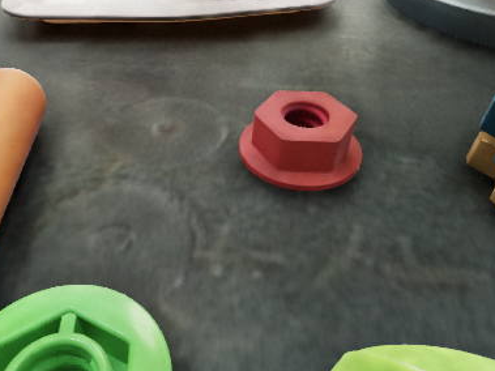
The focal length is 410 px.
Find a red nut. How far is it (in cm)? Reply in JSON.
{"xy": [308, 160], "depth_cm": 10.3}
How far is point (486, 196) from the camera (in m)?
0.103
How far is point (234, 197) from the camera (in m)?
0.104
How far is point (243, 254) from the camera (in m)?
0.091
